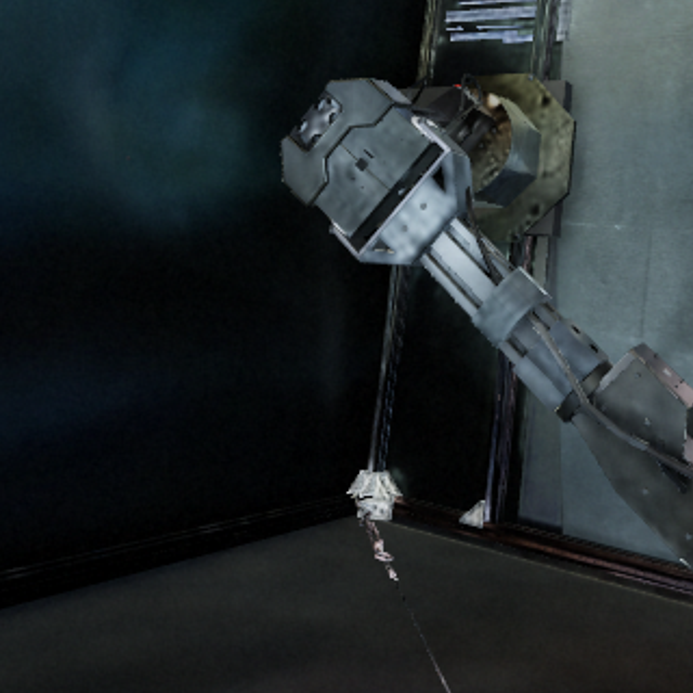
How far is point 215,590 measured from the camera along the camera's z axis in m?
0.76

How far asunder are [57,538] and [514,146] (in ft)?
1.81

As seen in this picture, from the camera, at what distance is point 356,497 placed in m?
1.02

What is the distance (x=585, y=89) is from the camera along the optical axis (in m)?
0.89

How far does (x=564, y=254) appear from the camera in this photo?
91.3 cm

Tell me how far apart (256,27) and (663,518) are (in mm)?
656

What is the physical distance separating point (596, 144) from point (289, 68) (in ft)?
1.21

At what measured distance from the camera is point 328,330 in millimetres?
1002

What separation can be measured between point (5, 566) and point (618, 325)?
603mm

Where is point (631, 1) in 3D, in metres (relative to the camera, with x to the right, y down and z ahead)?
(0.336, -0.407, 0.857)

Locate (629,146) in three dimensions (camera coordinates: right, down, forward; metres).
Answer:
(0.325, -0.228, 0.862)

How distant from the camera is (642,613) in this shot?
76.5cm

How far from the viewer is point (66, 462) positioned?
2.380 feet

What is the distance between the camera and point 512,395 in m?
0.95

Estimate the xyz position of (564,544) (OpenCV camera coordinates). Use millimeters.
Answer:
(238, 203, 896)

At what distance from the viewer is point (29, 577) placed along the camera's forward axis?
69.2cm
